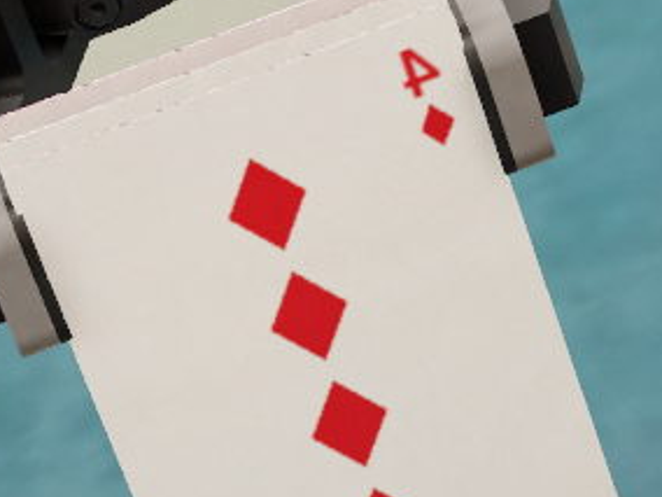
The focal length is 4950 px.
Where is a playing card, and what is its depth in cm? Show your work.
Location: (276, 432)
Opposite edges: (109, 440), (542, 277)
Size in pixels = √((542 − 109)² + (440 − 277)²) = 463 px
Real size ≈ 5.7 cm
Depth = focal length × real size / size in pixels = 4950 × 5.7 / 463 = 60.9 cm
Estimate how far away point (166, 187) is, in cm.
59.3
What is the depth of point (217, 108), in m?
0.59
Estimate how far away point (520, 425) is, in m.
0.62
